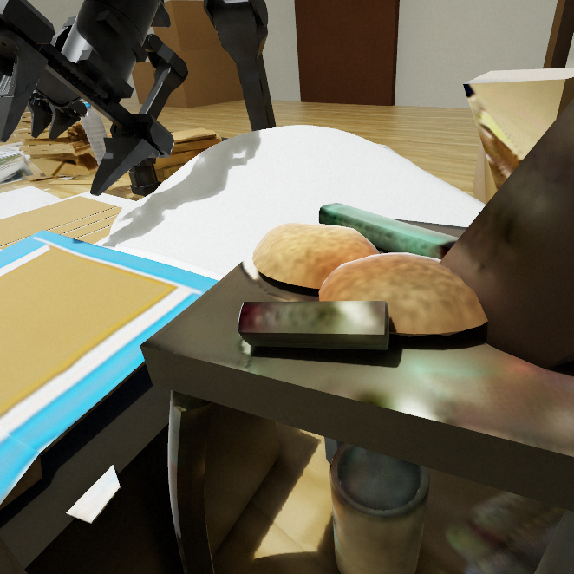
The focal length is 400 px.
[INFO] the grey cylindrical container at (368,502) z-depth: 9 inches
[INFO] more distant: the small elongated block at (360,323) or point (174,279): point (174,279)
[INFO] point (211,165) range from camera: 21 inches
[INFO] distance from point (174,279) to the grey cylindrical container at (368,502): 8 inches
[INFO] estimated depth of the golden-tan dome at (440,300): 6 inches
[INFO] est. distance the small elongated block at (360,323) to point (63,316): 10 inches
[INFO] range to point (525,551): 11 inches
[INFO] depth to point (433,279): 6 inches
